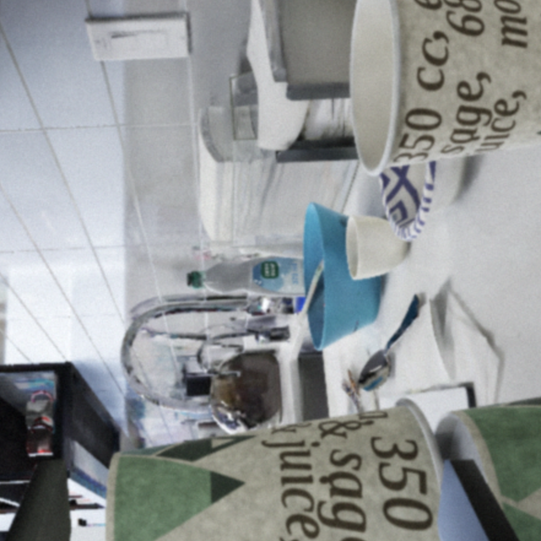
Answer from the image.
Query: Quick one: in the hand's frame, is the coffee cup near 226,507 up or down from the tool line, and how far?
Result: down 5.2 cm
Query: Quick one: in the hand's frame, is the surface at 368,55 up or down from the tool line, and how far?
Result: up 8.0 cm
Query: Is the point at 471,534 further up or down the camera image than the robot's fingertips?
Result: down
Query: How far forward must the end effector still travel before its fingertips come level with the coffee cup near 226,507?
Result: ~4.9 cm
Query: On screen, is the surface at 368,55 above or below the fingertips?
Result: above
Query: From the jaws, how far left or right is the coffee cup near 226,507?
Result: left 0.7 cm
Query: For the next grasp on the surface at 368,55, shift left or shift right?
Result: right
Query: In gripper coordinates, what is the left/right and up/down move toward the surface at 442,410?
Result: right 16.7 cm / down 20.4 cm
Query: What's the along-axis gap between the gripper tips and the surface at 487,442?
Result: ~3.1 cm
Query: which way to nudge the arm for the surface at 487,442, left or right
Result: right
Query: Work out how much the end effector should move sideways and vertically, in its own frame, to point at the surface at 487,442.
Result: right 6.9 cm / down 1.4 cm
